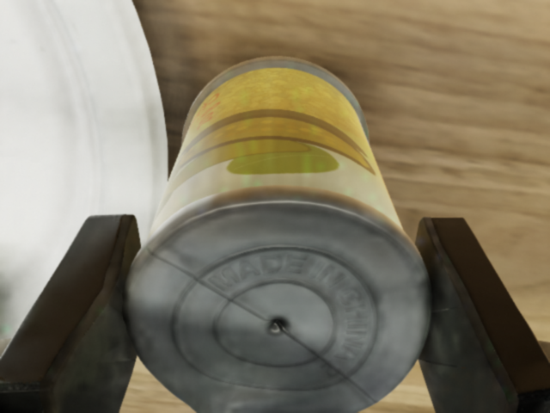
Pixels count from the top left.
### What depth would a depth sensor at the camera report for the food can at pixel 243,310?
79 mm.

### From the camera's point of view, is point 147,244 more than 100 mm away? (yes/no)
No.

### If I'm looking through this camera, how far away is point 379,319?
80 mm.

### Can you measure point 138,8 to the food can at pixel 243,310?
92 mm.

